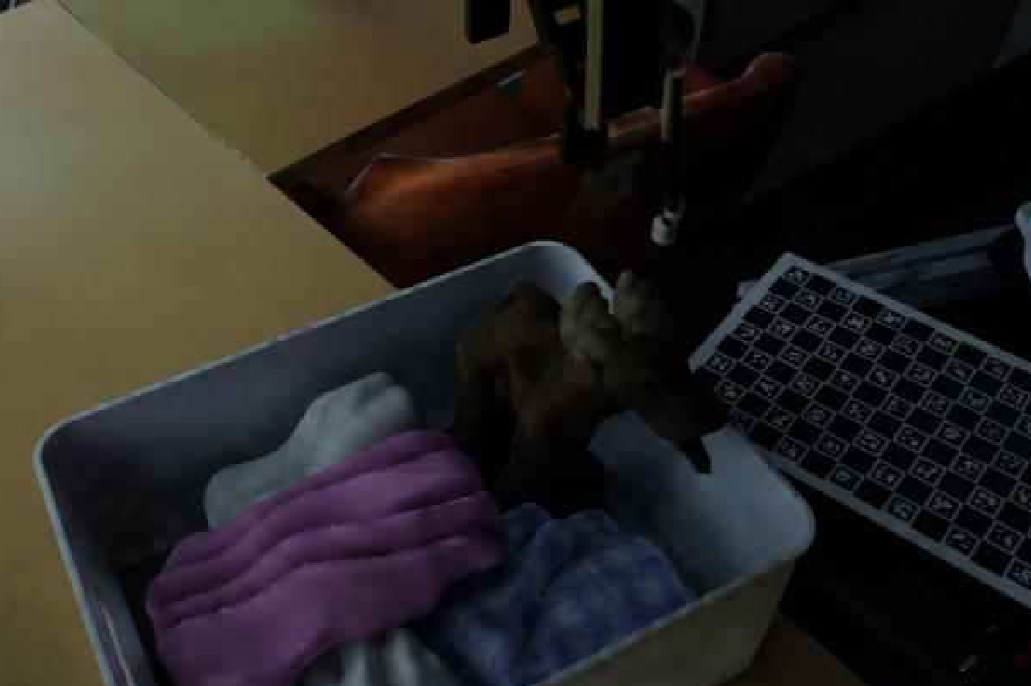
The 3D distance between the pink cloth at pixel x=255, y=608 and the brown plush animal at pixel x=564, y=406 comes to twenty-two centimetres.
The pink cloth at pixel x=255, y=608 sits sixty-one centimetres from the camera.
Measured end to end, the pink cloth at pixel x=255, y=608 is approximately twenty-one centimetres.
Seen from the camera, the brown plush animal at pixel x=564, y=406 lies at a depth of sixty-eight centimetres.
